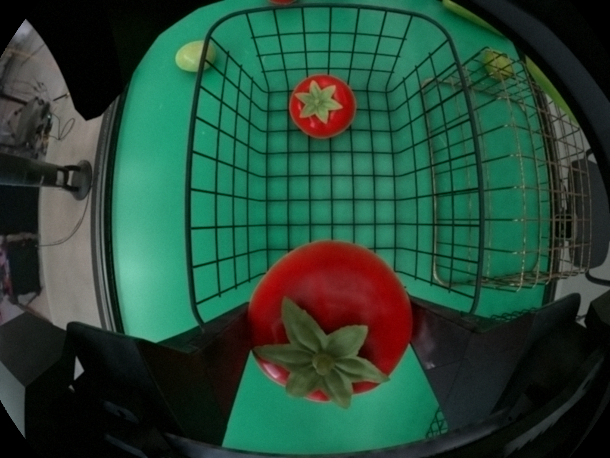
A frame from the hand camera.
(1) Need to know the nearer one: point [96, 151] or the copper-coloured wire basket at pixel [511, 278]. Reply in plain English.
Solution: Of point [96, 151] and the copper-coloured wire basket at pixel [511, 278], the lower depth value goes to the copper-coloured wire basket at pixel [511, 278].
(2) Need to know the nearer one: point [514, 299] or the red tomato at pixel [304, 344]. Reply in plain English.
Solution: Of point [514, 299] and the red tomato at pixel [304, 344], the lower depth value goes to the red tomato at pixel [304, 344].
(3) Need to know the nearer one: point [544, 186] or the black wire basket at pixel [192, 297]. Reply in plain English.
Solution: Of point [544, 186] and the black wire basket at pixel [192, 297], the lower depth value goes to the black wire basket at pixel [192, 297].
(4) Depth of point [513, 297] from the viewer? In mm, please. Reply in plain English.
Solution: Seen from the camera, point [513, 297] lies at a depth of 265 mm.
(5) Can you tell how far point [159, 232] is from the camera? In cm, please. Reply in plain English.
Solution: From where the picture was taken, point [159, 232] is about 28.7 cm away.
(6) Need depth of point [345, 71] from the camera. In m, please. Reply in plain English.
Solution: Along the camera's viewing axis, point [345, 71] is 0.268 m out.
